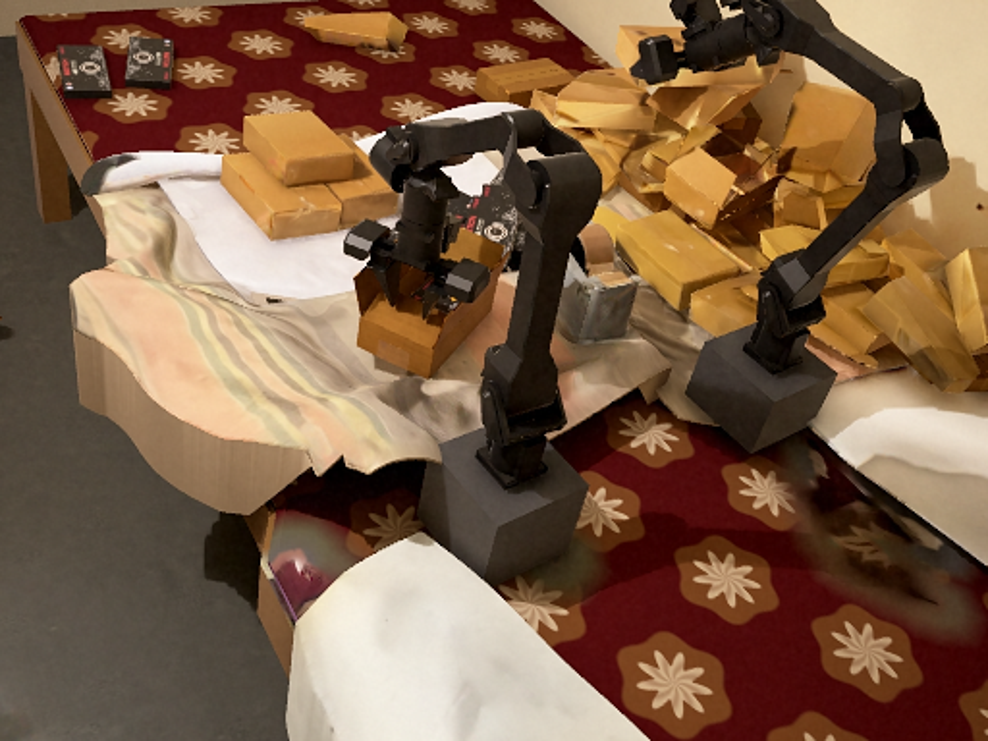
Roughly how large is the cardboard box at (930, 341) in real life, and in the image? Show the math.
Actual size ≈ 18.9 cm
Endpoints: (880, 289), (970, 381)
Size in the image = √((970 - 880)² + (381 - 289)²) = 129 px
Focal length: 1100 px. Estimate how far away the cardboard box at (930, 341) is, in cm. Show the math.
Depth = focal length · actual size / size in the image = 1100 · 18.9 / 129 = 161.2 cm
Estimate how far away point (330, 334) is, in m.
1.567
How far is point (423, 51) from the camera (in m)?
2.430
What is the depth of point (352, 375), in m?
1.504
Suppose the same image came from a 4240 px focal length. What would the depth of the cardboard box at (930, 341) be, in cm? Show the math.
Depth = focal length · actual size / size in the image = 4240 · 18.9 / 129 = 621.2 cm
